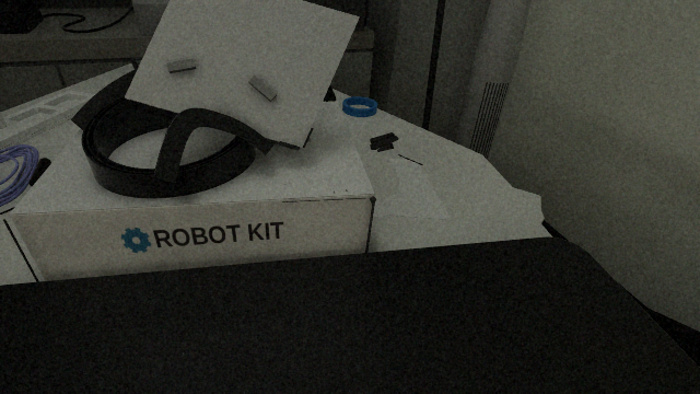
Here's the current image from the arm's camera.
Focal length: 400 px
I need to know: is the spot at pixel column 563, row 99 nearer the camera than the spot at pixel column 438, row 68 is?
A) Yes
B) No
A) Yes
I need to know: is the spot at pixel column 95, row 250 nearer the camera than the spot at pixel column 599, row 32 is?
A) No
B) Yes
B) Yes
I need to know: is the spot at pixel column 65, row 322 nearer the camera than the spot at pixel column 401, row 12 is?
A) No
B) Yes
B) Yes
